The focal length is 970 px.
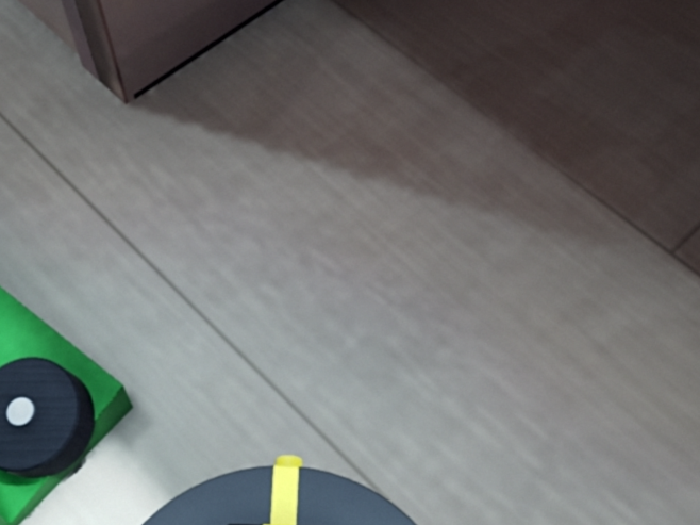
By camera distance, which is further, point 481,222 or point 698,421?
point 481,222

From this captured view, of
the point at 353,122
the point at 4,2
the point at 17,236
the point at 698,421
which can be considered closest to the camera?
the point at 698,421

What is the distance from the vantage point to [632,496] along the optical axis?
0.433 metres

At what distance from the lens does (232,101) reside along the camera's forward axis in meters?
0.551

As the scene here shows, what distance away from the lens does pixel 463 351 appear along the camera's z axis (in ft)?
1.542

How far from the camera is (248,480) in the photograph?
8.04 inches

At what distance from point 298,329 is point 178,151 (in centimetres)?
12.9

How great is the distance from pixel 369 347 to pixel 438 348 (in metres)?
0.033

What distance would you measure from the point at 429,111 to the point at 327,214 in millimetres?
90

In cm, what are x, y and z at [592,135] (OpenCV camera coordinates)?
(13.3, -7.0, 54.1)

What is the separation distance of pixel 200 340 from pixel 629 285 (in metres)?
0.215

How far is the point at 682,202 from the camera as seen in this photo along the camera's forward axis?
20.38 inches

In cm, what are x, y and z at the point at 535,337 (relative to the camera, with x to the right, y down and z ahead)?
(9.0, 3.6, 47.5)

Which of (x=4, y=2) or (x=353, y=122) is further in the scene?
(x=4, y=2)

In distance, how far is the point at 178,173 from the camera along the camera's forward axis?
0.524 metres

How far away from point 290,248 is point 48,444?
0.159 m

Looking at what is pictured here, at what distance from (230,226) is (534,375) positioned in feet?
0.565

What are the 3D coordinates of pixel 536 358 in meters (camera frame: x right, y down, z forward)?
(0.090, 0.046, 0.469)

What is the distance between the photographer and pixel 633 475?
43.9 cm

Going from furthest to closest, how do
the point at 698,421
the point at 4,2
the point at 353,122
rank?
the point at 4,2 → the point at 353,122 → the point at 698,421

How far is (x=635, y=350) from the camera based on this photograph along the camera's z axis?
0.472m

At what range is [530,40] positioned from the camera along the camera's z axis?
577mm

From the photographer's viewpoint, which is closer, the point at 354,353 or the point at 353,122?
the point at 354,353
